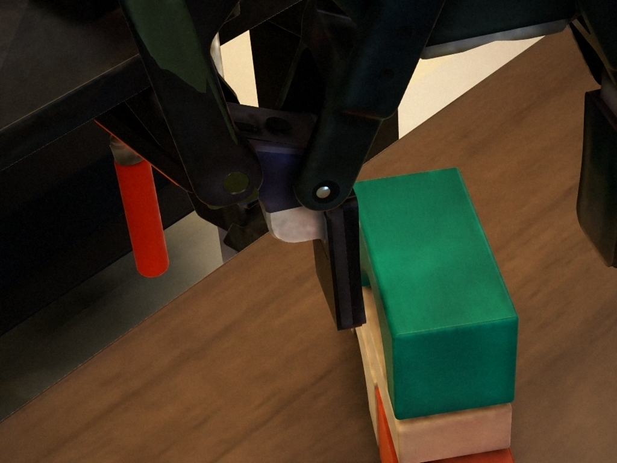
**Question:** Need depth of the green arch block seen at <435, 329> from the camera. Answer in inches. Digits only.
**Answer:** 11.0

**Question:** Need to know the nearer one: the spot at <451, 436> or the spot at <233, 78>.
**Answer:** spot at <451, 436>

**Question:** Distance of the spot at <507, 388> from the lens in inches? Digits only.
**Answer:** 11.6

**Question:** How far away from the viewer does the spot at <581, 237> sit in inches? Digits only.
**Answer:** 16.1

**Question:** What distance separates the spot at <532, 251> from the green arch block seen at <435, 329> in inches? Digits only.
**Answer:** 5.4

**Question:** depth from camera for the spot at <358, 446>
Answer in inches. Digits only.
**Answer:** 13.8

